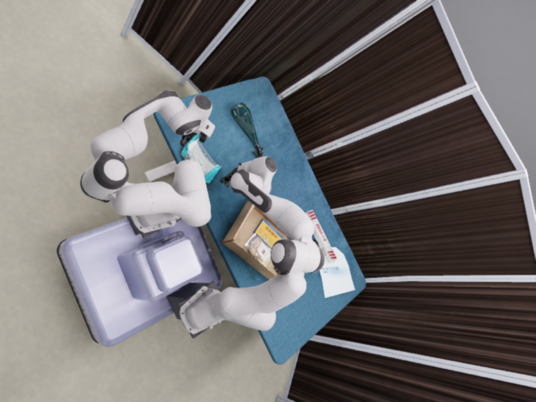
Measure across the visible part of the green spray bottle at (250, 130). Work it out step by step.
True size ~ 29.4 cm
Edge pixels: (235, 104), (263, 152)
Size in the image = sqrt((263 - 235)**2 + (152 - 104)**2) = 56 px
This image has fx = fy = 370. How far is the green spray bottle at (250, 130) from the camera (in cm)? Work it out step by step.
Depth = focal length * true size / size in the image = 370 * 29.4 / 56 = 194.2 cm
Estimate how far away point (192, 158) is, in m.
1.76
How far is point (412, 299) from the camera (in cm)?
207.5
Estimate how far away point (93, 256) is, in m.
1.82
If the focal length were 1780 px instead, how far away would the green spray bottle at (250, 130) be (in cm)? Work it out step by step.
Depth = focal length * true size / size in the image = 1780 * 29.4 / 56 = 934.5 cm
